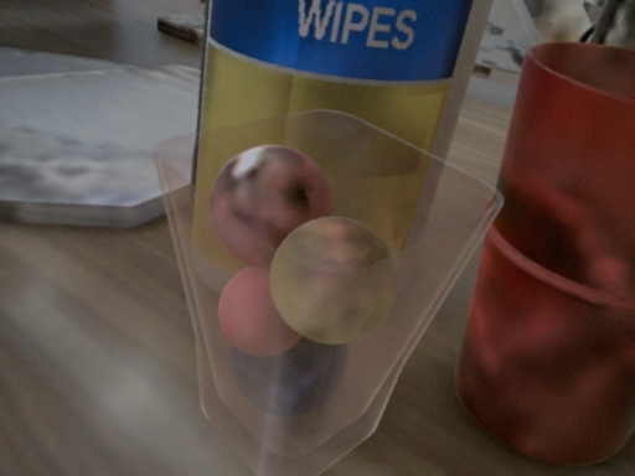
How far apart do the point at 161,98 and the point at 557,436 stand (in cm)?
34.7

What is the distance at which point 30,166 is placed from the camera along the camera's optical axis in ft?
1.07

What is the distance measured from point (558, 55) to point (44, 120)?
0.30m

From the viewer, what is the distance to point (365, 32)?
0.674 feet

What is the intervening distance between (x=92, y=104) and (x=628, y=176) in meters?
0.35

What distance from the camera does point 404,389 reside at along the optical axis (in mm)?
240

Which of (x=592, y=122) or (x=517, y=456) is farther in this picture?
(x=517, y=456)

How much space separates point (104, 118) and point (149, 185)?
98 millimetres

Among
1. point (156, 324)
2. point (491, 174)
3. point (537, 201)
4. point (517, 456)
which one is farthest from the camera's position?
point (491, 174)

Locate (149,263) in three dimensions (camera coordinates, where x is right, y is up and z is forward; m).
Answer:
(-0.079, -0.012, 0.288)

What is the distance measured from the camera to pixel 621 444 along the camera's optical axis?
0.722 feet

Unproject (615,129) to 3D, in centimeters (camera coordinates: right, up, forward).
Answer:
(8.0, 2.9, 16.3)

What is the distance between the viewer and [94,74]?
0.47m

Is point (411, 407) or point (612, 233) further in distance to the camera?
point (411, 407)

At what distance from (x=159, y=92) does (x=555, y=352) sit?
352mm

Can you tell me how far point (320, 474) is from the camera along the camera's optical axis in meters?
0.20

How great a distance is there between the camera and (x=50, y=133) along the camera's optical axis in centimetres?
36.5

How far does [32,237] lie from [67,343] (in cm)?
8.2

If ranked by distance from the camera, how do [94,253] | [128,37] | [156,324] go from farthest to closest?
[128,37]
[94,253]
[156,324]

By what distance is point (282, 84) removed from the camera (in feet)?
0.71

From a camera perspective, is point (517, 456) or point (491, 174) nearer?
point (517, 456)

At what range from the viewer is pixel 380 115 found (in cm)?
22.2

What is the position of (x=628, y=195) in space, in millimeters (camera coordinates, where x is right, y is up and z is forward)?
(85, 12, 168)
